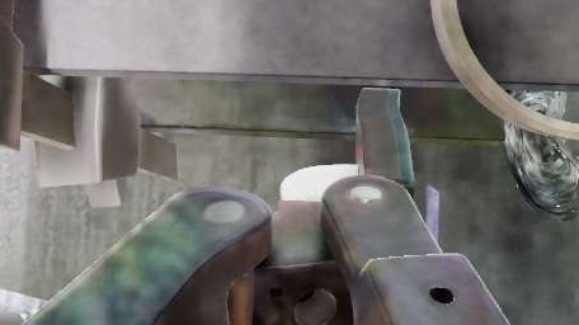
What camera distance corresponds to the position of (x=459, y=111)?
100.9cm

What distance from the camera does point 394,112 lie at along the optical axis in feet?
0.507

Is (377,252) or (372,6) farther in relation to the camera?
(372,6)

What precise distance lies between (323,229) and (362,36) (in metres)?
0.156

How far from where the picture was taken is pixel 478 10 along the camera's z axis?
10.55 inches

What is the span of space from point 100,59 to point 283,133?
2.515 ft

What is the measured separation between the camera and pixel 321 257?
12.1 cm

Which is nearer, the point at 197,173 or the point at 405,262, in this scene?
the point at 405,262

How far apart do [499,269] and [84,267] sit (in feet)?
1.618

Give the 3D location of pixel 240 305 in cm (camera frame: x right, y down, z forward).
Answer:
(-0.6, 1.8, 11.8)

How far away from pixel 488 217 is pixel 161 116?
0.393 metres

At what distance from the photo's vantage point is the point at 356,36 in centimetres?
27.1

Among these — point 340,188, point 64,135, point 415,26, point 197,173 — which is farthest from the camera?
point 197,173

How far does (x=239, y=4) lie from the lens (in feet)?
0.904

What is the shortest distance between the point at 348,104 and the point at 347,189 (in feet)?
2.964

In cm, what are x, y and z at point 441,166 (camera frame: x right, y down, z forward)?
(17.8, 0.5, 110.3)

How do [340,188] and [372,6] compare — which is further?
[372,6]

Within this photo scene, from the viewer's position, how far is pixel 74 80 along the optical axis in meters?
0.326

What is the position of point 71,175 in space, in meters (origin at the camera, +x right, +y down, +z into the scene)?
(-0.075, 0.005, 0.329)

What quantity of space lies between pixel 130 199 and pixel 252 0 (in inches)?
34.97

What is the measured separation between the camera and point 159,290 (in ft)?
0.334

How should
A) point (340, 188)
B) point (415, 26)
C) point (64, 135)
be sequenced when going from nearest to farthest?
point (340, 188) < point (415, 26) < point (64, 135)

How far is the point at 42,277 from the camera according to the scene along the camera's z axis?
3.759 feet
